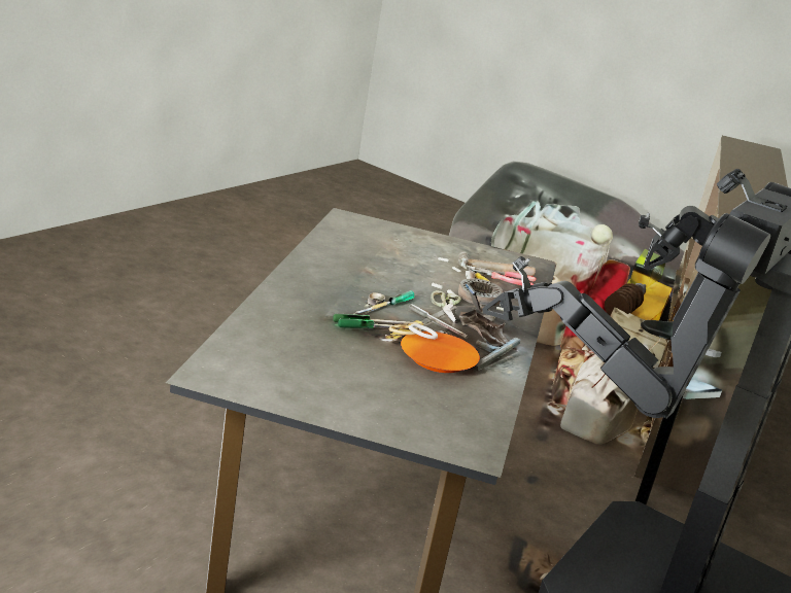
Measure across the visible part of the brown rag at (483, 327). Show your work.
True size ≈ 14.1 cm
Opposite edges: (459, 315), (505, 338)
Apparent size = √((505 − 459)² + (338 − 315)²) = 51 px
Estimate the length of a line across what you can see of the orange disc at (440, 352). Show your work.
True size ≈ 20.3 cm
Opposite edges: (401, 339), (475, 364)
Apparent size = √((475 − 401)² + (364 − 339)²) = 78 px
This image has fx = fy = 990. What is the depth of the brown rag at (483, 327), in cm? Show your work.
Depth = focal length × true size / apparent size = 990 × 14.1 / 51 = 273.7 cm
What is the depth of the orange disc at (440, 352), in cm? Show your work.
Depth = focal length × true size / apparent size = 990 × 20.3 / 78 = 257.7 cm
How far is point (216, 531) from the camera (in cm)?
256.4
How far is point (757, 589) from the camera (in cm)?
271.0
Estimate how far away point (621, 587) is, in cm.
262.3
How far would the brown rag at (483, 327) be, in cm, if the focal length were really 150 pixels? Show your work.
Depth = focal length × true size / apparent size = 150 × 14.1 / 51 = 41.5 cm
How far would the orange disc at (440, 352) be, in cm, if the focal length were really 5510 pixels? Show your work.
Depth = focal length × true size / apparent size = 5510 × 20.3 / 78 = 1434.0 cm
